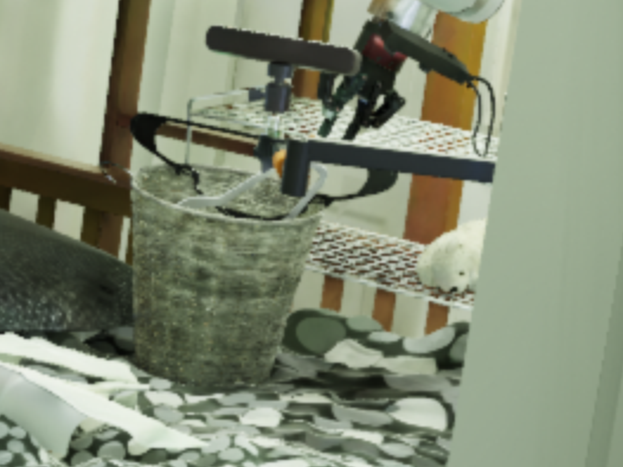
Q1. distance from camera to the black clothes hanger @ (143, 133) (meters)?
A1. I'd say 3.99 meters.

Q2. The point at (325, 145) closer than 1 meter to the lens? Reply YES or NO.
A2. NO

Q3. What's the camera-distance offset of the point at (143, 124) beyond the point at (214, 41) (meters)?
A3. That's about 0.93 meters.

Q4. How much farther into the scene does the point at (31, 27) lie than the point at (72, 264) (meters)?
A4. Something like 1.10 meters.

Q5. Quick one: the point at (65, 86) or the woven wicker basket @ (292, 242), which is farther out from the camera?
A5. Probably the point at (65, 86).

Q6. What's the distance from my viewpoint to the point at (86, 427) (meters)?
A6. 3.69 meters or so.

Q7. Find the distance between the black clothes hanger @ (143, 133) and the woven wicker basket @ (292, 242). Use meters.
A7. I get 0.32 meters.

